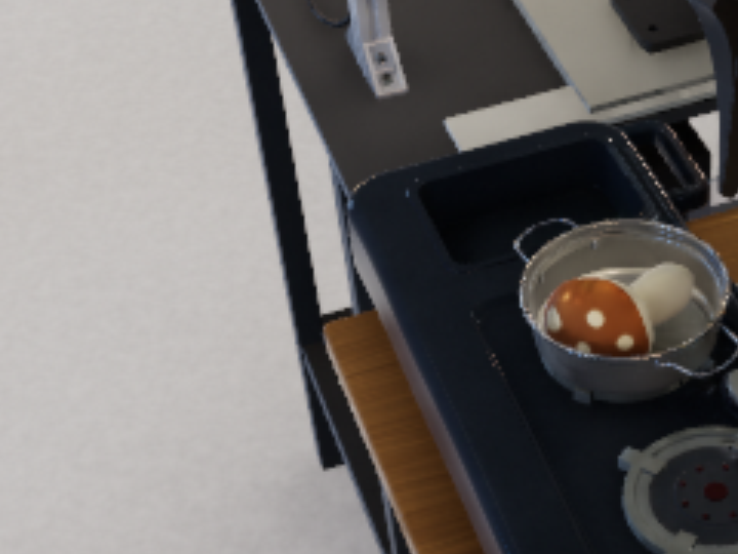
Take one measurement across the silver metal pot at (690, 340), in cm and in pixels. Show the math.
True size ~ 9.8 cm
Edges: (526, 314), (731, 291)
Apparent size = sqrt((731 - 526)**2 + (314 - 291)**2) = 206 px
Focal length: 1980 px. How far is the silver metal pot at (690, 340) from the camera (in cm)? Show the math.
Distance from the camera = focal length * true size / apparent size = 1980 * 9.8 / 206 = 94.2 cm
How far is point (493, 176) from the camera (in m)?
1.064
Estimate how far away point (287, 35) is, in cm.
125.5
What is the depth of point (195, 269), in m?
2.142
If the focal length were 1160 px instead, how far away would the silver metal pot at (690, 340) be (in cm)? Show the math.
Distance from the camera = focal length * true size / apparent size = 1160 * 9.8 / 206 = 55.2 cm
